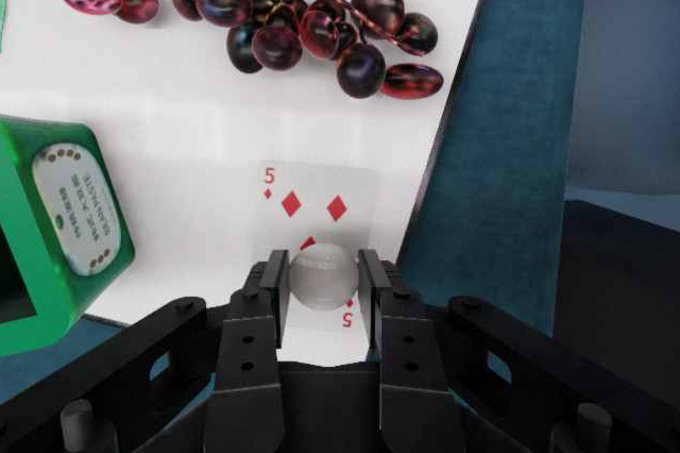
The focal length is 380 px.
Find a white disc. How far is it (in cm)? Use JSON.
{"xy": [325, 279], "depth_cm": 15.1}
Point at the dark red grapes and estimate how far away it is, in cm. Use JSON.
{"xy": [271, 45], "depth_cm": 12.9}
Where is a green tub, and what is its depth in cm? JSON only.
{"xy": [26, 249], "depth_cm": 12.6}
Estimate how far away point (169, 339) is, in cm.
9.5
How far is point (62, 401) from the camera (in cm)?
7.3
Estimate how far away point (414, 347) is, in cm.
8.0
